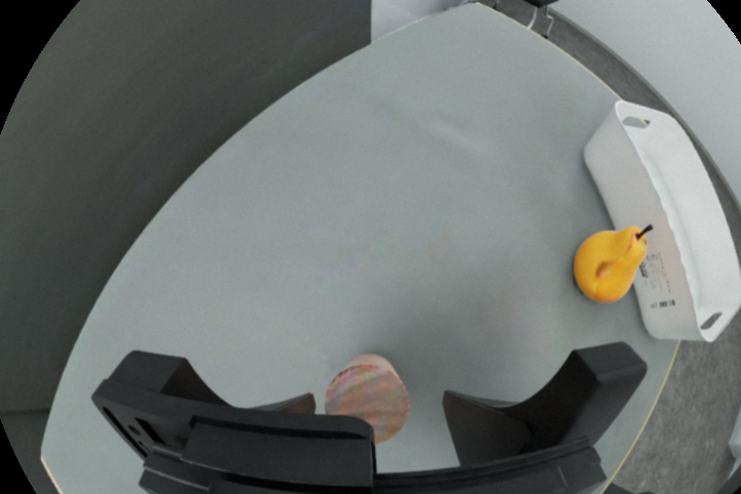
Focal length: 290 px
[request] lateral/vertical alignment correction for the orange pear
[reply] right: 21 cm, then up: 6 cm
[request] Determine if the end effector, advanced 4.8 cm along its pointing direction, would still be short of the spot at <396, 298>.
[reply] yes
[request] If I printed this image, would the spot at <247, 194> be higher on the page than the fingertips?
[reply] yes
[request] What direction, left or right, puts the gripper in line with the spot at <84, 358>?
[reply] left
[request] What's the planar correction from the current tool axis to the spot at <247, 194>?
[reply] left: 13 cm, then up: 9 cm
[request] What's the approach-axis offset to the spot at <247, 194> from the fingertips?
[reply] roughly 17 cm
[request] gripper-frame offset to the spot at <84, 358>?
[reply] left: 38 cm, then down: 5 cm, then forward: 5 cm
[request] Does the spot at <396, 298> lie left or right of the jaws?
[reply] right
